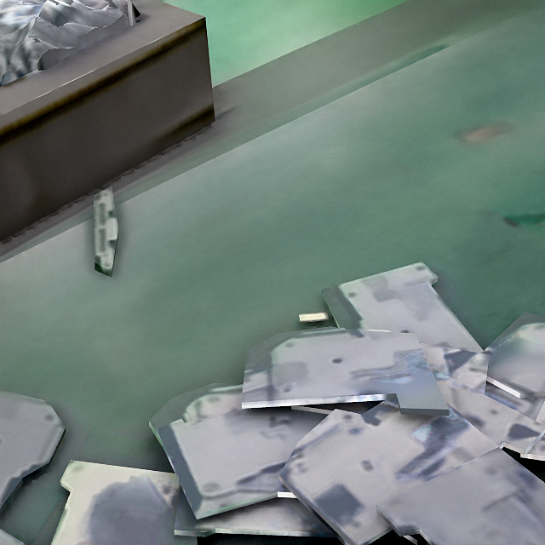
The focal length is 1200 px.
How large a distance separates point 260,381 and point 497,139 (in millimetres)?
169

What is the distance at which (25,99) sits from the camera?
0.396 metres

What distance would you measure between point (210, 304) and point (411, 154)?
0.363 ft

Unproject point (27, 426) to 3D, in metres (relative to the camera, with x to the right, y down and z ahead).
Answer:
(-0.068, 0.043, 0.332)

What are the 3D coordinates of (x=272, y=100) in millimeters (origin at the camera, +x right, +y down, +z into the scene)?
(0, -69, 482)

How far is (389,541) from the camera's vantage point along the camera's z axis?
0.301 metres

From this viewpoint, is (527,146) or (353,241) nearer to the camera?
(353,241)

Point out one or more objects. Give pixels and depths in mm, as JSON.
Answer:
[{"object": "large dark grey tray", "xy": [119, 94], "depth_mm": 423}, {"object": "grey plate", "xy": [352, 361], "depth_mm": 334}, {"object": "small grey bar", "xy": [102, 204], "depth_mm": 414}]

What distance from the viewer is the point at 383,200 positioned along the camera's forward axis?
42.1cm

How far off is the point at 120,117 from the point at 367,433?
6.70 inches

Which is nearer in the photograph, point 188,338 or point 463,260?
point 188,338

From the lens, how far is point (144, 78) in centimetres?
43.0

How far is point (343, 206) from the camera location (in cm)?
41.8

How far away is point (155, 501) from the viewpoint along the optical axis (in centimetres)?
31.0

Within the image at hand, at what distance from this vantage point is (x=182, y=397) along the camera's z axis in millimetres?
336

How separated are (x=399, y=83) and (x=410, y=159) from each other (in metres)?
0.057

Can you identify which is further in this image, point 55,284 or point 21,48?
point 21,48

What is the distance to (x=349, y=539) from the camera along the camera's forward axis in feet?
0.938
